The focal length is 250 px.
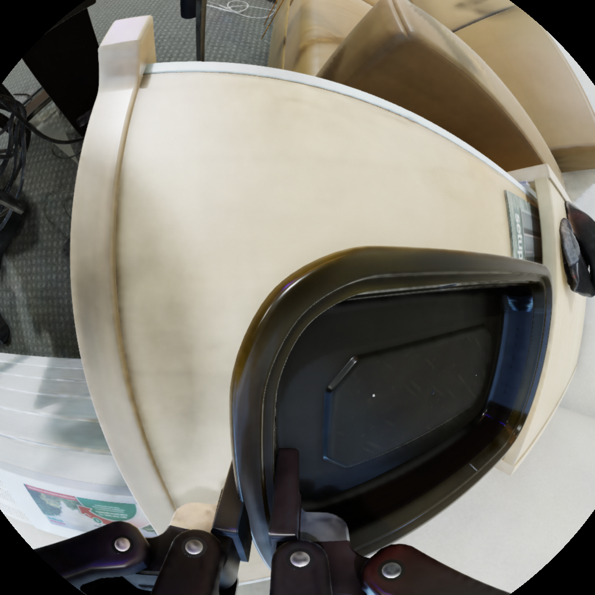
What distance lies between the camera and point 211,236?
0.284 ft

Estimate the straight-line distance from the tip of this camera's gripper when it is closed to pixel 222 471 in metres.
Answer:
0.04

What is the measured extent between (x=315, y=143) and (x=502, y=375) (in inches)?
8.58

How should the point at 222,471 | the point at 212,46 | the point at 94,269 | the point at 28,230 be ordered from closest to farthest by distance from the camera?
the point at 94,269, the point at 222,471, the point at 28,230, the point at 212,46

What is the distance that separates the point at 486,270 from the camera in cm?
7.3

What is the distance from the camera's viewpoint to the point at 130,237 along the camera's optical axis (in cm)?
7.6

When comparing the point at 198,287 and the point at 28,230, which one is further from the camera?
the point at 28,230

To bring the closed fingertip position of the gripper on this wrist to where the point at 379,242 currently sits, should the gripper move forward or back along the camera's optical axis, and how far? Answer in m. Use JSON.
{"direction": "forward", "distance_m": 0.035}

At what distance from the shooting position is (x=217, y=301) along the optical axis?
0.09 m

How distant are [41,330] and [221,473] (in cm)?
94.9

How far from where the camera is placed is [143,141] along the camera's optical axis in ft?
0.24

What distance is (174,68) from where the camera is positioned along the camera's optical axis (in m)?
0.07

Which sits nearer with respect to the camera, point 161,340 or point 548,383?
point 161,340

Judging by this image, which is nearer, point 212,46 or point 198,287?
point 198,287

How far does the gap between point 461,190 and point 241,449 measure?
0.19 metres

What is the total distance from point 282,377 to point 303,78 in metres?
0.14

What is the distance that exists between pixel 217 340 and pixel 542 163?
1.926 ft

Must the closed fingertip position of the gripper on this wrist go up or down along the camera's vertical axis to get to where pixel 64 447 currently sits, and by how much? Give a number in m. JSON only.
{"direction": "down", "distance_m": 0.132}

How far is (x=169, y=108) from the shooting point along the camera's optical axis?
73 mm

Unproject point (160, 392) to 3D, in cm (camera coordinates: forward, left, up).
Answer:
(8.4, 5.4, -3.7)

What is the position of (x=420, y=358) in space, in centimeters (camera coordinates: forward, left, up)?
(11.6, -6.3, -3.1)

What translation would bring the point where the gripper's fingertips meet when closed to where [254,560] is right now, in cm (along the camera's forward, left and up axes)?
(2.9, 2.0, -12.6)

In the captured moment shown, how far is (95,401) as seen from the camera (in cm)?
7.1

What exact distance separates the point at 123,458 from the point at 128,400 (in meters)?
0.03

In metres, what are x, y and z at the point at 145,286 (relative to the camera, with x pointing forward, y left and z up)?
(0.079, 0.055, 0.004)

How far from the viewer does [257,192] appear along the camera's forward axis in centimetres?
9.1

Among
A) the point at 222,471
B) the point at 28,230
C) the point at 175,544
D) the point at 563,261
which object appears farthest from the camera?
the point at 28,230
